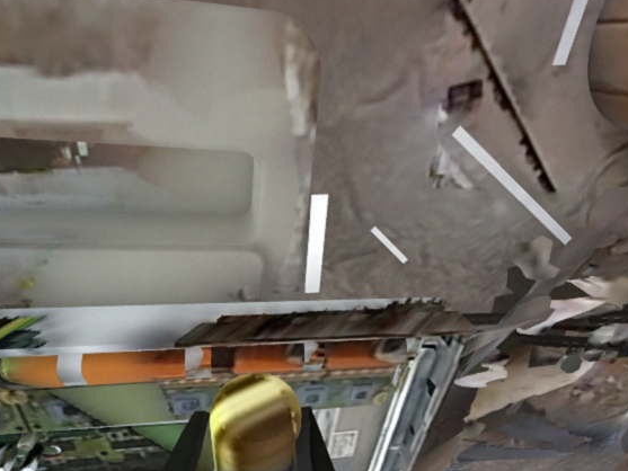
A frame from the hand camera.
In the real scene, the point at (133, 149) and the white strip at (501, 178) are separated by 53.8 cm, point to point.
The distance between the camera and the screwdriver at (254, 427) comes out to 7.6 cm.
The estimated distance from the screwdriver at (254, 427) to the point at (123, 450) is 24.6 cm.
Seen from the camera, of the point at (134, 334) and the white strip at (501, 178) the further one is the white strip at (501, 178).
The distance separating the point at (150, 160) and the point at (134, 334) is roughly 12.2 cm.
